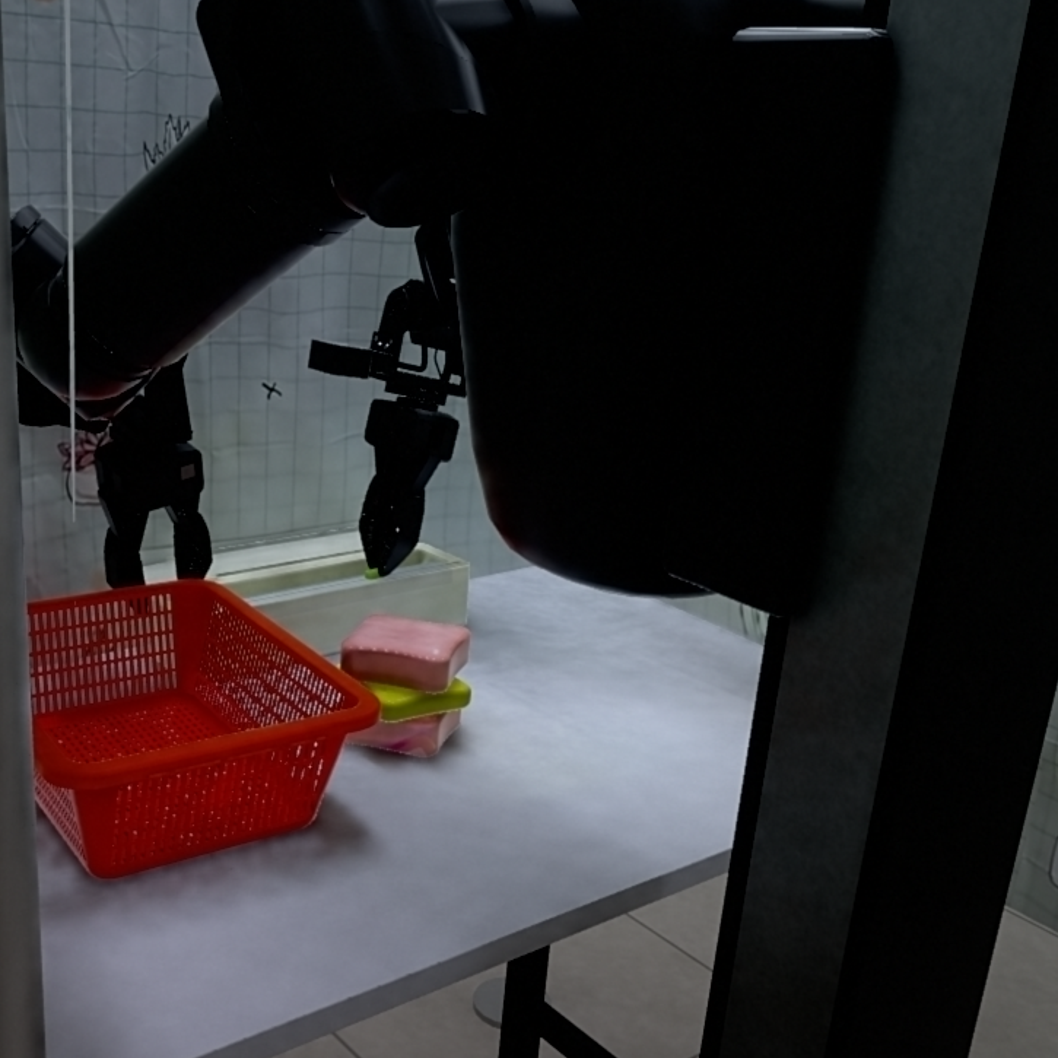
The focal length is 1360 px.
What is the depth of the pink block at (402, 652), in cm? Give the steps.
Physical size ≈ 11.5 cm
Edge pixels: (341, 644), (466, 662)
Apparent size = sqrt((466 - 341)^2 + (662 - 644)^2) = 126 px
Depth = focal length * physical size / apparent size = 1360 * 11.5 / 126 = 124.1 cm
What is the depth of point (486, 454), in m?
0.790
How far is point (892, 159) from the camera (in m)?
0.613
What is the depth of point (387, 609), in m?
1.397
